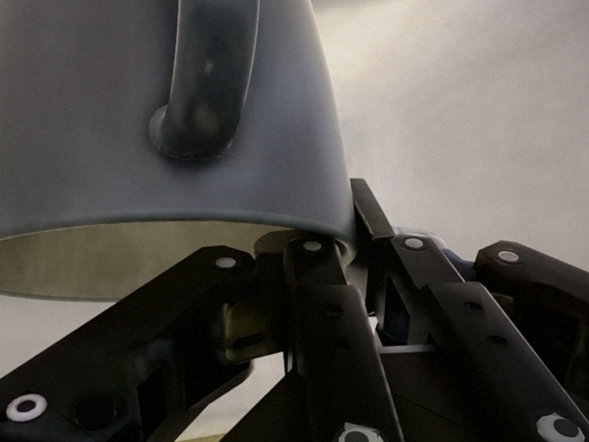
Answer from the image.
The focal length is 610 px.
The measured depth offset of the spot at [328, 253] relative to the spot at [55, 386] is 3.8 cm.
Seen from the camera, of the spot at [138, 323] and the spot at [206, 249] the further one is the spot at [206, 249].
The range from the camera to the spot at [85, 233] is 19.0 cm.
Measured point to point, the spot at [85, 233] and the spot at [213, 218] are 9.6 cm apart.
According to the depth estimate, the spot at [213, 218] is 10.9 cm from the camera.
